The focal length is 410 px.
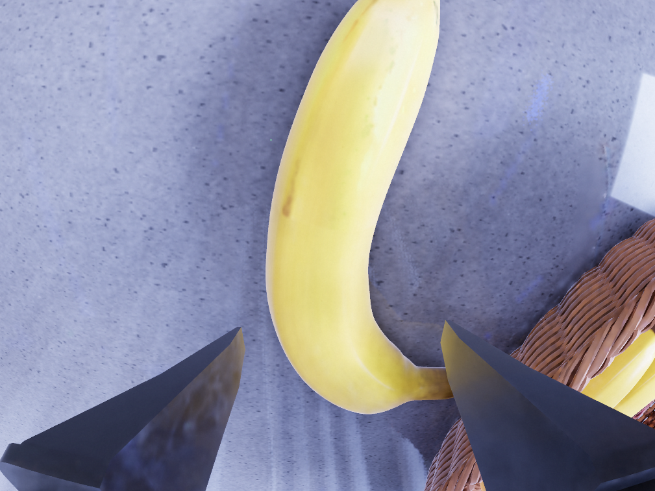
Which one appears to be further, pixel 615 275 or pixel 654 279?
pixel 615 275

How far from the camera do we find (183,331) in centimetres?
19.8

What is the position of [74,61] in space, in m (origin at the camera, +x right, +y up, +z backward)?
(-0.100, 0.074, -0.130)

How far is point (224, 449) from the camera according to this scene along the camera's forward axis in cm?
25.4

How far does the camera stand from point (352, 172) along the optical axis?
4.92 inches

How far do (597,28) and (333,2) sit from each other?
114 millimetres

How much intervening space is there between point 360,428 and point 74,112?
9.44 inches

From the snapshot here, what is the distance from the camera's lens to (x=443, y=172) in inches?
6.50

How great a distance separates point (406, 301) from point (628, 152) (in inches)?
5.46

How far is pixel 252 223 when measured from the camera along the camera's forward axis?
0.171 metres

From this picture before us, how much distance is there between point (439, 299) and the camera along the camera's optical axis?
0.198 metres

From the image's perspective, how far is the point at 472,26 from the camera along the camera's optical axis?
135 millimetres

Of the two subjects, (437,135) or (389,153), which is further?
(437,135)

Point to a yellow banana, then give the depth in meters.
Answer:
[369,85], 0.114 meters

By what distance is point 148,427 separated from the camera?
0.232ft

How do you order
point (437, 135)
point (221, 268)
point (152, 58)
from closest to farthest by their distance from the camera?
point (152, 58) → point (437, 135) → point (221, 268)

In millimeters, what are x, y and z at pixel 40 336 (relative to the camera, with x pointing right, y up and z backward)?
(-169, -51, -196)
